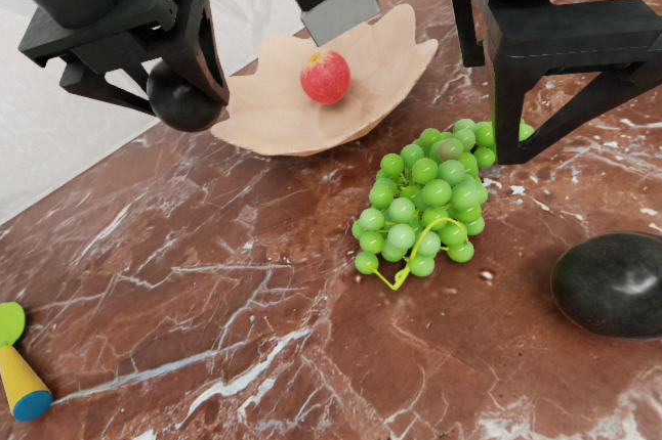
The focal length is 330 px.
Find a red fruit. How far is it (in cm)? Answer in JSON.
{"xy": [320, 68], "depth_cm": 36.1}
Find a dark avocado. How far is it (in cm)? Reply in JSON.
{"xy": [636, 288], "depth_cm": 15.7}
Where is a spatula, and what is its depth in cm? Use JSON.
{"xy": [24, 389], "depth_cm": 28.9}
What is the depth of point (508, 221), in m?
0.257
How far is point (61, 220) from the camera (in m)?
0.476
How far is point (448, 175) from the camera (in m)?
0.222
